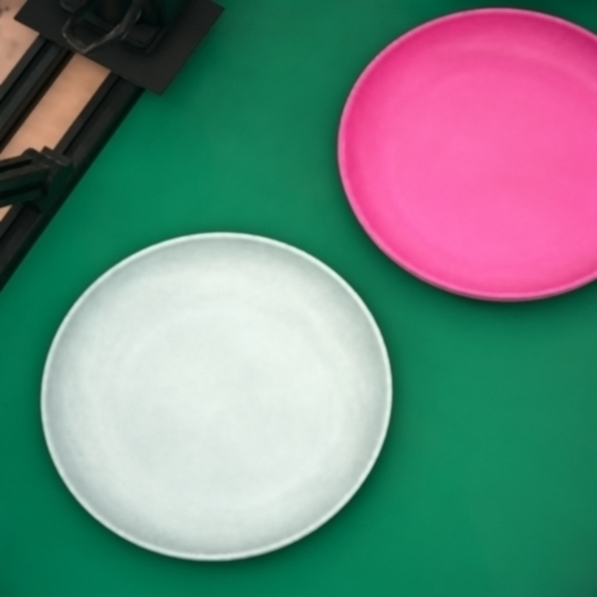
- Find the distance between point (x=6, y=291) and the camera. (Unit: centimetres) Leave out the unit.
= 103.8
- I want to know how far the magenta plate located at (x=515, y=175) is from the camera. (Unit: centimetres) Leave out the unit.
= 105.5
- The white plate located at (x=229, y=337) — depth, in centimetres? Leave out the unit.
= 101.6
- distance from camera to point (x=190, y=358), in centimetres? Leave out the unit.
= 101.1
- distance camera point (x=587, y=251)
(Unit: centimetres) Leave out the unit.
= 102.9
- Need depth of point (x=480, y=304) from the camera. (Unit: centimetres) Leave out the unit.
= 102.7
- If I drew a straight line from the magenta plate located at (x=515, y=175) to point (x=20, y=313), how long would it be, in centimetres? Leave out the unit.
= 31.0
